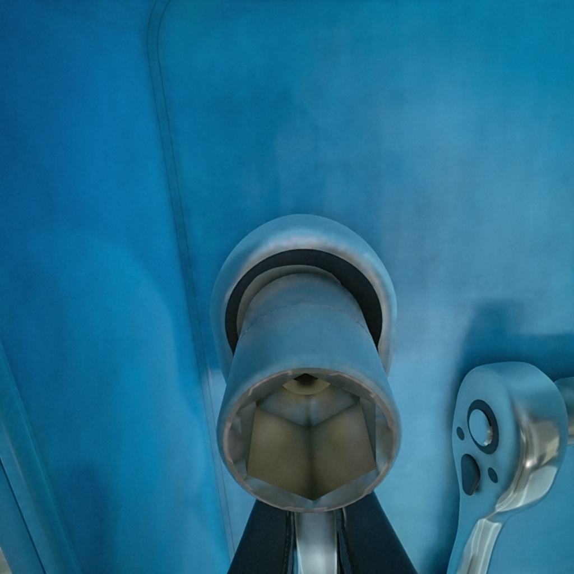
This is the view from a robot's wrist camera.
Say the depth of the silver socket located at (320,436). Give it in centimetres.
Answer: 5
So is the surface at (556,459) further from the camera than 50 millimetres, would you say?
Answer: yes
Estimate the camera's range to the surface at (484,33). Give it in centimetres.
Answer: 9
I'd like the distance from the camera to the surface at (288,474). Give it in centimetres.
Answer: 5
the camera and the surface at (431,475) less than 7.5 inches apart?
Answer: yes
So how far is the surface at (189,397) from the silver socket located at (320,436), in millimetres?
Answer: 64
